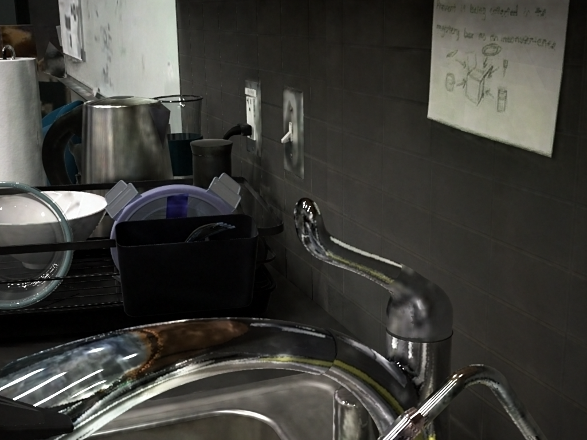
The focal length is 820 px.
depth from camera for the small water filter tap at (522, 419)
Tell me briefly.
The small water filter tap at (522, 419) is at a depth of 0.332 metres.
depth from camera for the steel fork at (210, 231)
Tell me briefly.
The steel fork at (210, 231) is at a depth of 0.864 metres.
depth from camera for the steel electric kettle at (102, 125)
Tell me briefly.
The steel electric kettle at (102, 125) is at a depth of 1.208 metres.
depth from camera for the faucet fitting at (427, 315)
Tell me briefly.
The faucet fitting at (427, 315) is at a depth of 0.530 metres.
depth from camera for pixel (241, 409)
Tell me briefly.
Pixel (241, 409) is at a depth of 0.778 metres.
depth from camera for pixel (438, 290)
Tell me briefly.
Pixel (438, 290) is at a depth of 0.541 metres.
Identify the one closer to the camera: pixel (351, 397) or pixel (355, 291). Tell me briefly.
Of pixel (355, 291) and pixel (351, 397), the one nearer the lens is pixel (351, 397).
